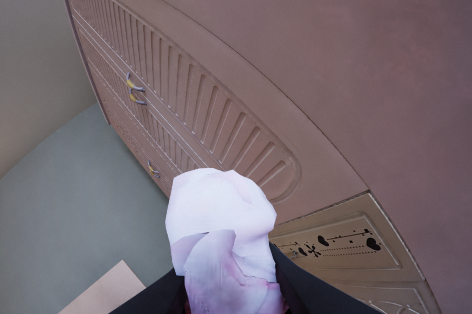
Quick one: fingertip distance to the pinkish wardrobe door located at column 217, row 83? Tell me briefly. The gap is 0.347 meters.
